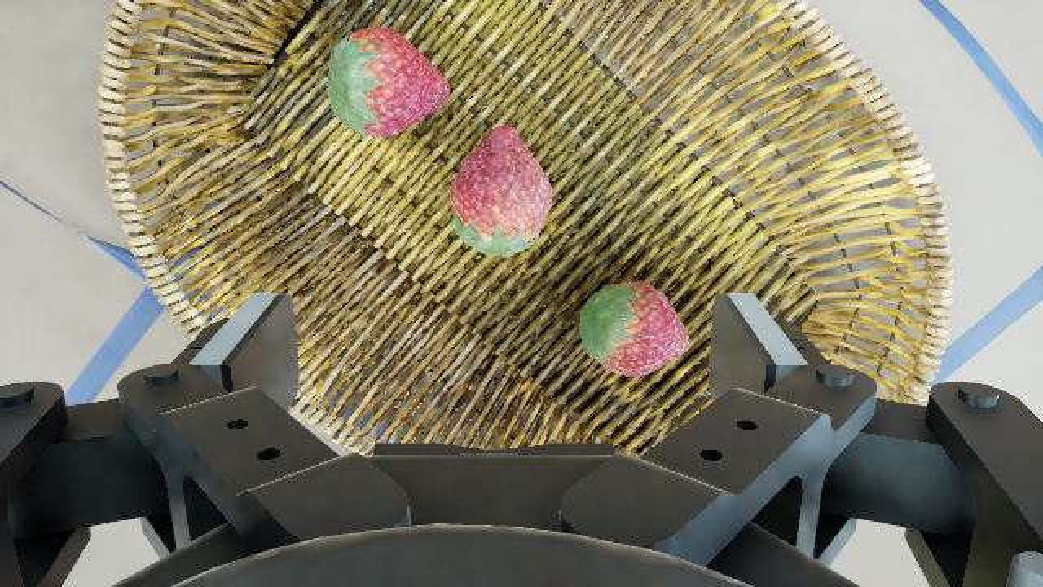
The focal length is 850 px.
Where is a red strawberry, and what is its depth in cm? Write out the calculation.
Position in the image: (642, 333)
Edges: (605, 285), (653, 369)
Size in pixels = √((653 − 605)² + (369 − 285)²) = 97 px
Real size ≈ 3.2 cm
Depth = focal length × real size / size in pixels = 850 × 3.2 / 97 = 28.0 cm
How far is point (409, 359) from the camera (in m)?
0.303
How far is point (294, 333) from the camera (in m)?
0.170
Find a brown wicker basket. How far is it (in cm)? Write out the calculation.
Position in the image: (276, 147)
Edges: (123, 229), (948, 229)
Size in pixels = 948 − 123 = 825 px
Real size ≈ 25.3 cm
Depth = focal length × real size / size in pixels = 850 × 25.3 / 825 = 26.1 cm
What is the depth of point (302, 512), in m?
0.080
